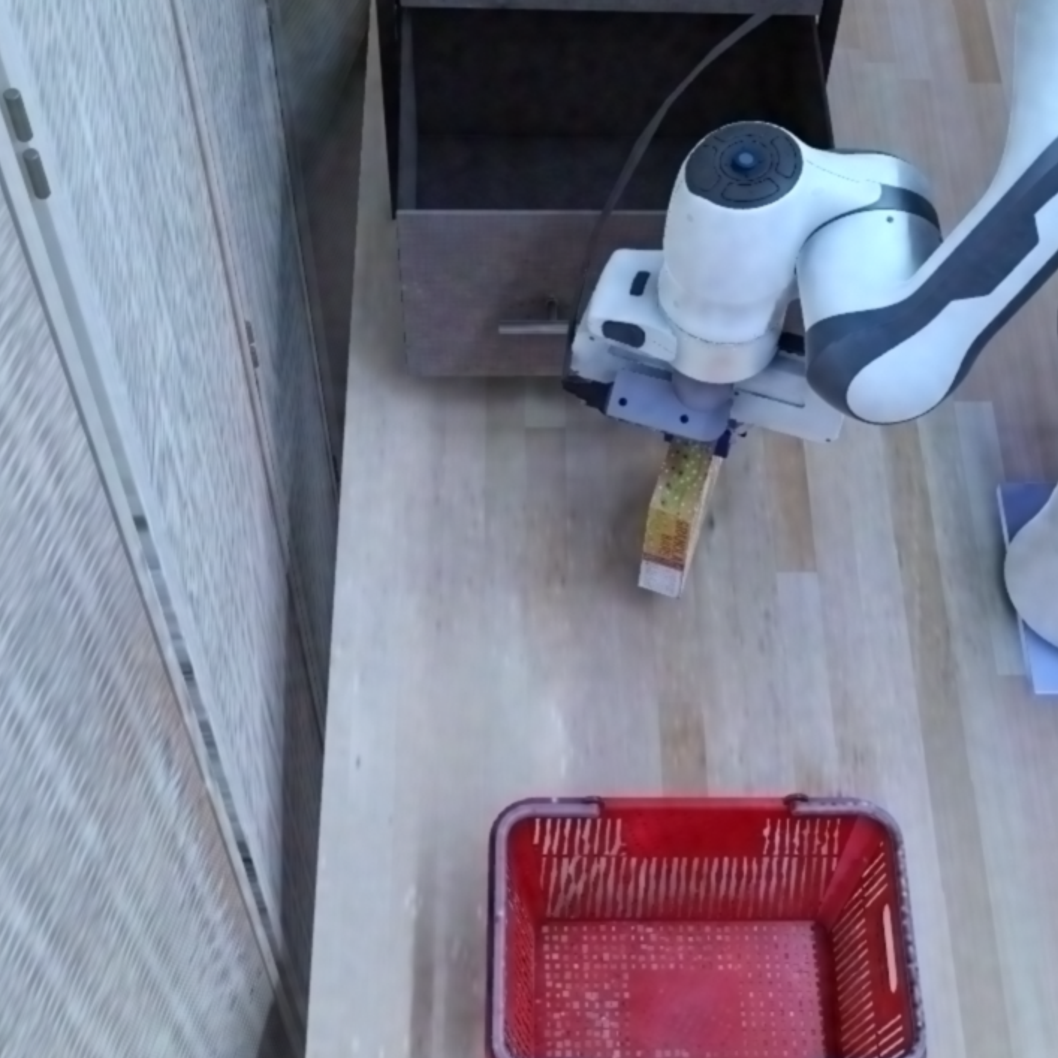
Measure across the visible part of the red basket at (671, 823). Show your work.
True span ~ 27.8 cm
Edge pixels: (486, 949), (915, 947)
Span in pixels = sqrt((915 - 486)**2 + (949 - 947)**2) = 429 px
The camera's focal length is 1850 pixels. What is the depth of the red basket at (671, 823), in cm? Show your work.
Distance = focal length * true span / span in pixels = 1850 * 27.8 / 429 = 119.9 cm
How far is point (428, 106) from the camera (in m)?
1.67
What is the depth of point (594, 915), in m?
1.34
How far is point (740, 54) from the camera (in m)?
1.63
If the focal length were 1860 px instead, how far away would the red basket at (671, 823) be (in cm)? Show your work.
Distance = focal length * true span / span in pixels = 1860 * 27.8 / 429 = 120.5 cm
